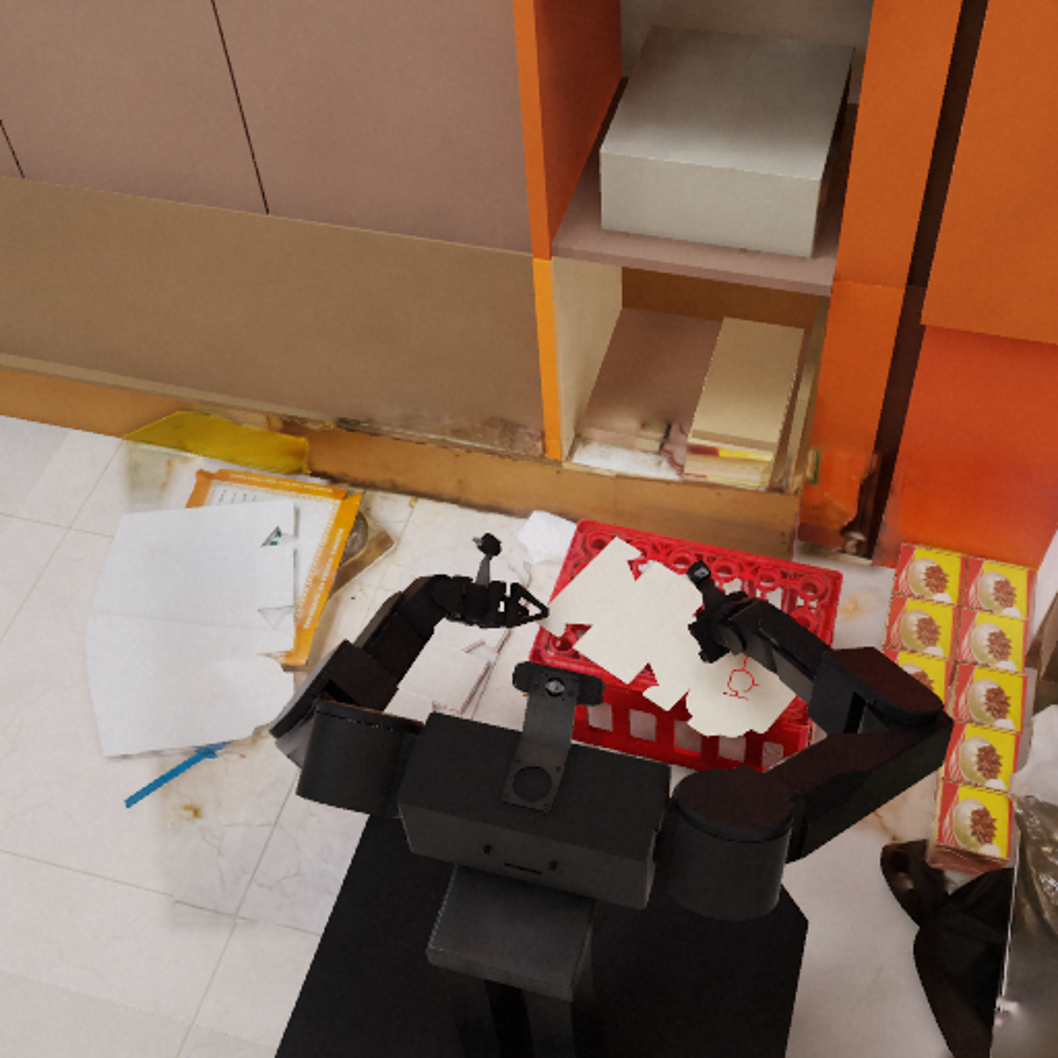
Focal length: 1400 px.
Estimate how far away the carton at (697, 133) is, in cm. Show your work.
Physical size ≈ 31.9 cm
Endpoints: (612, 121), (836, 153)
Size in pixels = √((836 - 612)² + (153 - 121)²) = 226 px
Distance from the camera = focal length × physical size / size in pixels = 1400 × 31.9 / 226 = 197.6 cm
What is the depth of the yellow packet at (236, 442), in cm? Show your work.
Physical size ≈ 30.5 cm
Endpoints: (151, 423), (303, 458)
Size in pixels = √((303 - 151)² + (458 - 423)²) = 156 px
Distance from the camera = focal length × physical size / size in pixels = 1400 × 30.5 / 156 = 273.7 cm
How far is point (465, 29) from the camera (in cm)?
181.6
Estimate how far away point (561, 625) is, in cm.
216.0
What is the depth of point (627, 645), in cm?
212.9
